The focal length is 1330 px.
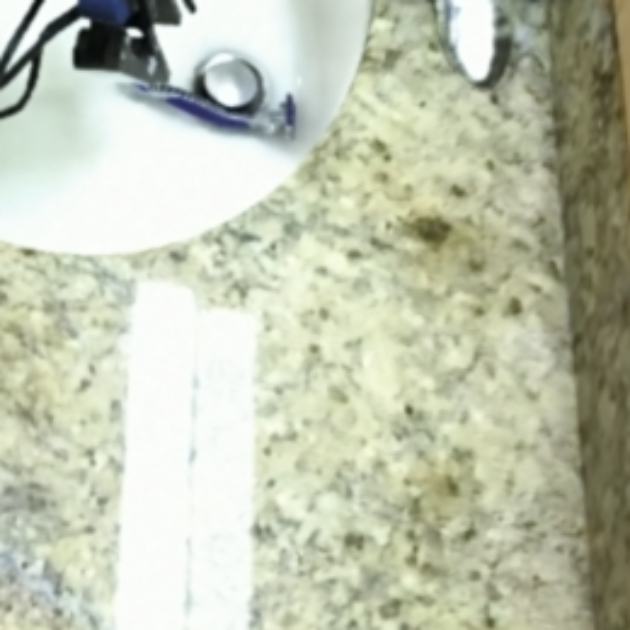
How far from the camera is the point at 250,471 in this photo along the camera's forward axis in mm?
646

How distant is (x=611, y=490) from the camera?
664 millimetres

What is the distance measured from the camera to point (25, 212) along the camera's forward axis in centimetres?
80.2

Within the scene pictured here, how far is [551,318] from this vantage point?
0.728 metres

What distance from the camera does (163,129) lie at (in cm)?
88.1

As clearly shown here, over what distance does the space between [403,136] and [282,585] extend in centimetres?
26.4

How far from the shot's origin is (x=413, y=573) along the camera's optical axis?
0.650 metres

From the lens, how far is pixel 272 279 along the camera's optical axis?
690 millimetres

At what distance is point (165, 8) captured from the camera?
0.804 metres

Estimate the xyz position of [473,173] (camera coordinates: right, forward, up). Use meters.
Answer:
(0.088, 0.750, 0.079)

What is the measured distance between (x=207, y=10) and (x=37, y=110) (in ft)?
0.509

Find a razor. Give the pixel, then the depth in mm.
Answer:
(219, 117), 889 mm

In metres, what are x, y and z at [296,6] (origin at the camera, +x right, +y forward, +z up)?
(-0.013, 0.934, 0.216)
